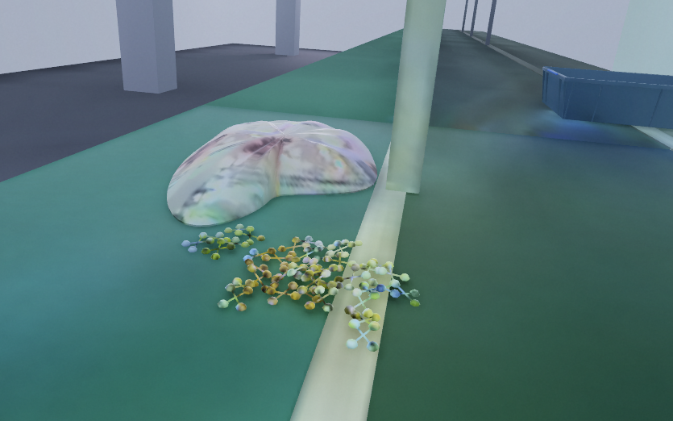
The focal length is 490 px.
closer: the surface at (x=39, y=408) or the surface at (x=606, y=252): The surface at (x=39, y=408)
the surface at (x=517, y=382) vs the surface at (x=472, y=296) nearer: The surface at (x=517, y=382)
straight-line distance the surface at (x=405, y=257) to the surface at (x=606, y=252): 24.1 centimeters
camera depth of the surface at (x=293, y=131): 79.8 centimeters
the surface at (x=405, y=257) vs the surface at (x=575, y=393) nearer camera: The surface at (x=575, y=393)
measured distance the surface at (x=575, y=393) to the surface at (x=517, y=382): 3.8 centimeters
